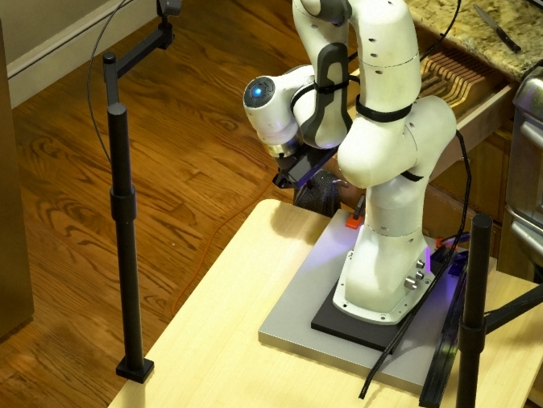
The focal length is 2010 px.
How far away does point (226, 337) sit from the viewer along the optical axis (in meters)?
3.916

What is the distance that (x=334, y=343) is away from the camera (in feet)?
12.658

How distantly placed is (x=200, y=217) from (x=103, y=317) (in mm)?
435

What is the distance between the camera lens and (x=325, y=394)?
380.4 centimetres

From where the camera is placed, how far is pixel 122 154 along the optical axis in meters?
3.456

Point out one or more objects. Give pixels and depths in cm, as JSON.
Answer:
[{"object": "paring knife", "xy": [507, 40], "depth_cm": 434.5}]

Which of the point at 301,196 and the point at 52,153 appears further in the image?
the point at 52,153

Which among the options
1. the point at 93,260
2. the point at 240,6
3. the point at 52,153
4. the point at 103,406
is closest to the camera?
the point at 103,406

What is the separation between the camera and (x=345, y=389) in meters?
3.813

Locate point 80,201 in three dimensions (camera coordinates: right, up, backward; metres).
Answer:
(-0.511, 0.005, -5.402)

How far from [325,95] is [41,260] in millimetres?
1604

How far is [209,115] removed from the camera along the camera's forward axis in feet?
18.565

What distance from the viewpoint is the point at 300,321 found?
3903 mm

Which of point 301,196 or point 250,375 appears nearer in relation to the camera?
point 250,375

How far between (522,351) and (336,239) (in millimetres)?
453

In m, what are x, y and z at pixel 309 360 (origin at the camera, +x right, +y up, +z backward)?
(0.074, -0.301, -3.869)

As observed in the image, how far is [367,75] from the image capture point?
3640 mm

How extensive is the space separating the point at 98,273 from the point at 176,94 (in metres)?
0.761
